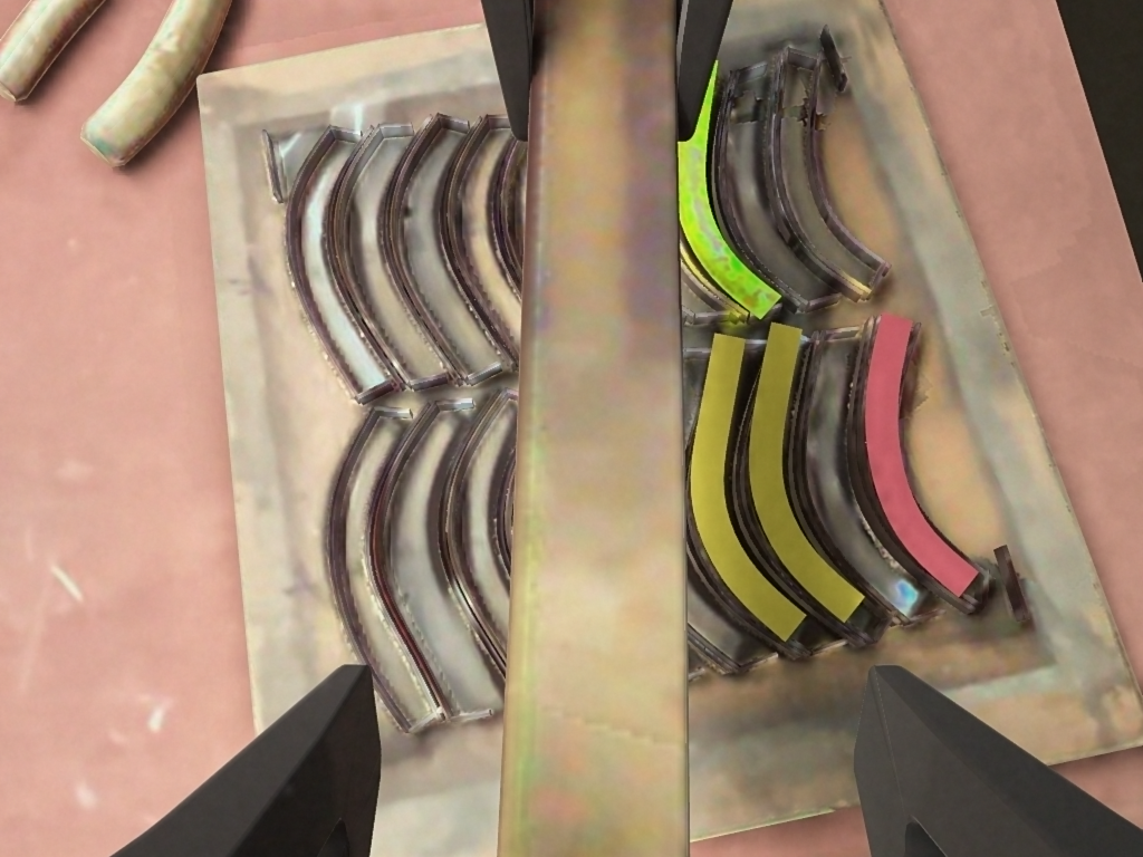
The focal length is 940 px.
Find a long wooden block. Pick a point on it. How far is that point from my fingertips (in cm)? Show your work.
Where the fingertips would meet: pixel (618, 710), depth ≈ 9.7 cm
Long wooden block: pixel (587, 763), depth ≈ 12.3 cm
Forward = object depth − fingertip depth = 12.3 − 9.7 = 2.6 cm
Right of the fingertips ≈ -0.3 cm
Down from the fingertips ≈ 1.5 cm
Total distance = √(forward² + right² + down²) = √(2.6² + (-0.3)² + 1.5²) = 3.0 cm
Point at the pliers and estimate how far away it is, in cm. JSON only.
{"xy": [153, 108], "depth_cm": 30.2}
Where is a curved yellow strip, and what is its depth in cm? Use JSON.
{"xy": [778, 504], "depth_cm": 25.0}
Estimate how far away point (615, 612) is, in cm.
12.9
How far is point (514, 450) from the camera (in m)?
0.264
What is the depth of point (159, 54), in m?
0.303
